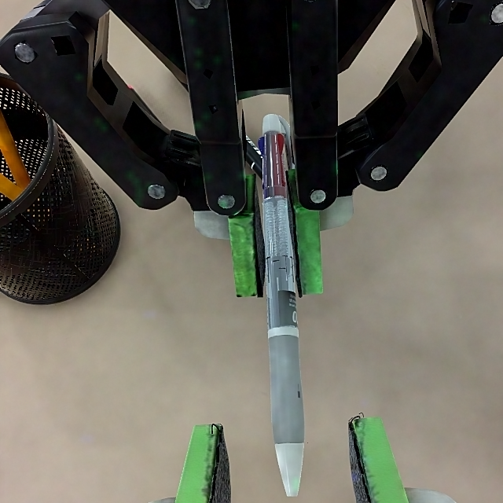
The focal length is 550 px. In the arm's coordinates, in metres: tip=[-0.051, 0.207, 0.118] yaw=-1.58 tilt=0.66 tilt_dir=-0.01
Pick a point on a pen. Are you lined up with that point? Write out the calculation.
Pen: at (269, 145)
Where the gripper would land if lowered vertically: (289, 454)
Offset right in the image ≈ 0.000 m
Offset up in the image ≈ 0.115 m
Image right, in the arm's axes = (cos(yaw), sin(yaw)) = (cos(-1.58), sin(-1.58)) = (-0.009, -1.000)
Image up, in the arm's axes = (-sin(yaw), cos(yaw)) = (1.000, -0.009)
Move = offset right × image right + offset up × image up = 0.000 × (-0.009, -1.000) + 0.115 × (1.000, -0.009) = (0.115, -0.001) m
New position = tip + move = (-0.051, 0.207) + (0.115, -0.001) = (0.064, 0.206) m
Distance to move = √(0.115² + (-0.001)²) = 0.115 m
Lined up (within 0.02 m)? 0.115 ≥ 0.02, so no
